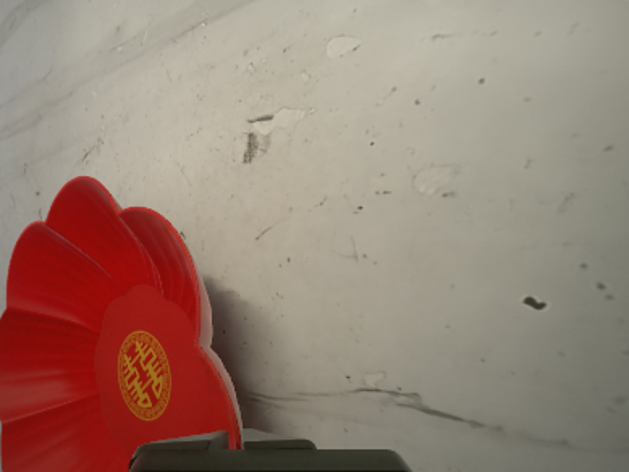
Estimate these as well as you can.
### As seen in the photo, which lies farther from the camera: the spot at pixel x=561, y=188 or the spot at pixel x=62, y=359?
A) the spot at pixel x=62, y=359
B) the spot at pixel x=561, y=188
A

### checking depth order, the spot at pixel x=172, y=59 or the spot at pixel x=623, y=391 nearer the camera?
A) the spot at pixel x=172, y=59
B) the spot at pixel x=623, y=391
B

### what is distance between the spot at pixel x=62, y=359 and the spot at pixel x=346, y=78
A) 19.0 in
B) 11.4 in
B

